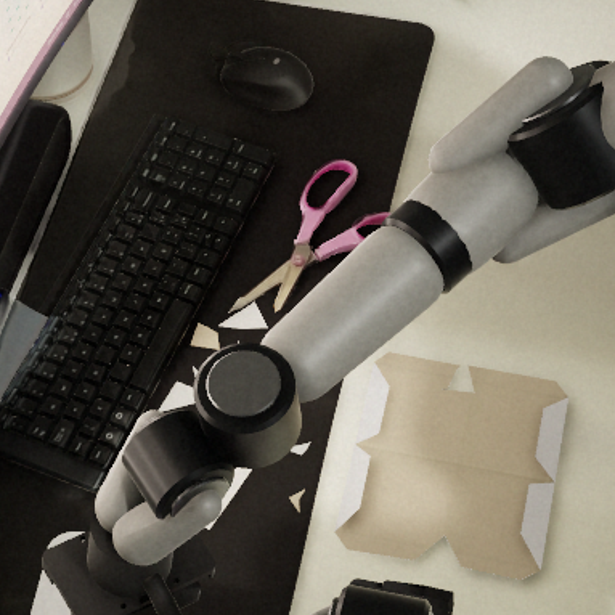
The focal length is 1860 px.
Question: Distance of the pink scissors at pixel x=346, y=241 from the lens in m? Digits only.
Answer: 1.56

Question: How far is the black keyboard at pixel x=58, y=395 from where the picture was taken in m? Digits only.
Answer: 1.46

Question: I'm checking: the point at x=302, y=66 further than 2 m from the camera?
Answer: no

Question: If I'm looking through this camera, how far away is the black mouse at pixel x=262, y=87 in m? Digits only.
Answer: 1.64

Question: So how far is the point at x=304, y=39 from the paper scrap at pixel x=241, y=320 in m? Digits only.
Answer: 0.32

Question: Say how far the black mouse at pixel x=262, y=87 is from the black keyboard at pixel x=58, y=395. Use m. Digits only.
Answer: 0.35

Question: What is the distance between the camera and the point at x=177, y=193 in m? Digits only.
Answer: 1.58

